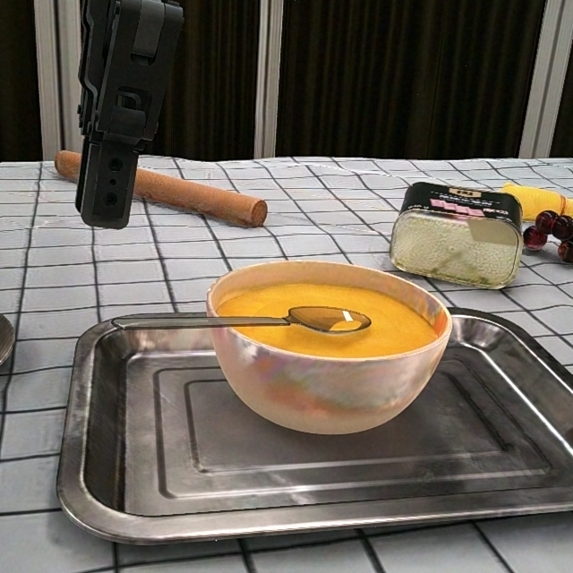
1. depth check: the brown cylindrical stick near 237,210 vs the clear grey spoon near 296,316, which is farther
brown cylindrical stick
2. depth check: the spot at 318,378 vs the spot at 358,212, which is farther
spot at 358,212
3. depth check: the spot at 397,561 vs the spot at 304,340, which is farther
spot at 304,340
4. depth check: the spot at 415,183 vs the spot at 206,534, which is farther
spot at 415,183
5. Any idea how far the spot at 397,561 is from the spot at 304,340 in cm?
10.9
